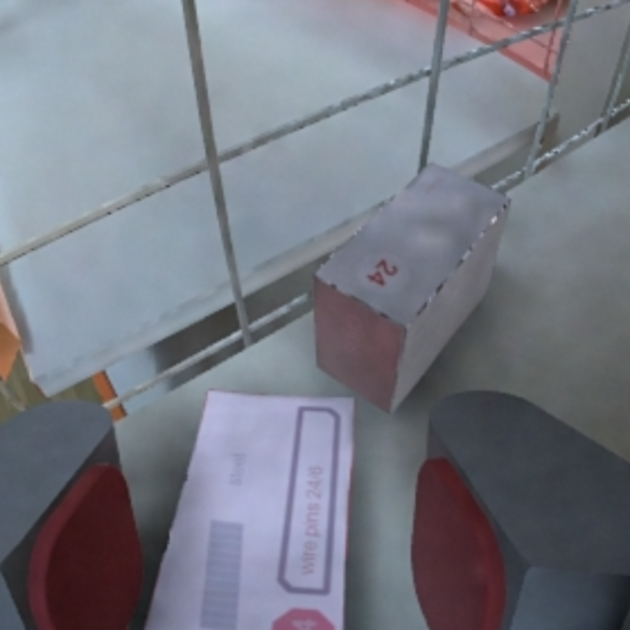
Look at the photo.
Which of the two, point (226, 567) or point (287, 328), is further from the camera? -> It's point (287, 328).
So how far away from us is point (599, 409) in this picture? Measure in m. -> It's about 0.148m away.
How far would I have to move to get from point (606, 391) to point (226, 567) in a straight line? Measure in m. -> Approximately 0.112m.
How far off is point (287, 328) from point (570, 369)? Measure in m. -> Best guess: 0.082m.
